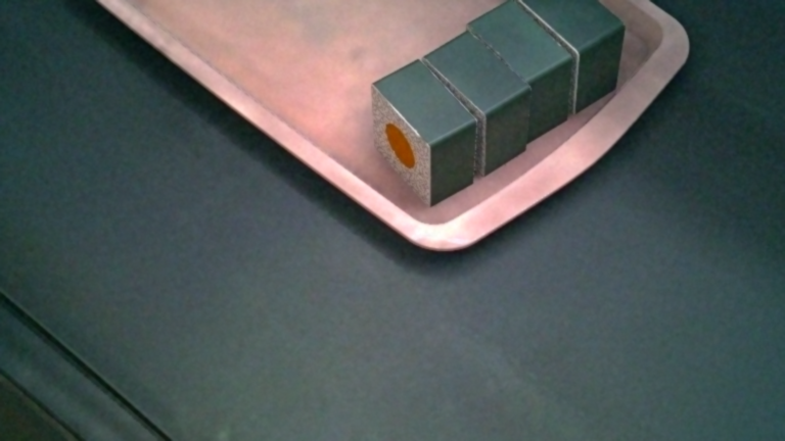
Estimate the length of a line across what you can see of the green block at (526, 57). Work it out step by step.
True span ≈ 5.1 cm
Edge pixels: (499, 5), (561, 123)
Span in the image = √((561 - 499)² + (123 - 5)²) = 133 px
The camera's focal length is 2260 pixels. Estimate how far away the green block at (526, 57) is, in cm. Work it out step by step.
Distance from the camera = focal length × true span / span in the image = 2260 × 5.1 / 133 = 86.7 cm
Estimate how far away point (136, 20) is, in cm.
88.3
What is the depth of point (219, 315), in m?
0.813
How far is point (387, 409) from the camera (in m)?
0.787
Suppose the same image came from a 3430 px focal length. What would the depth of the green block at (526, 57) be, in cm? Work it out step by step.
Distance from the camera = focal length × true span / span in the image = 3430 × 5.1 / 133 = 131.5 cm
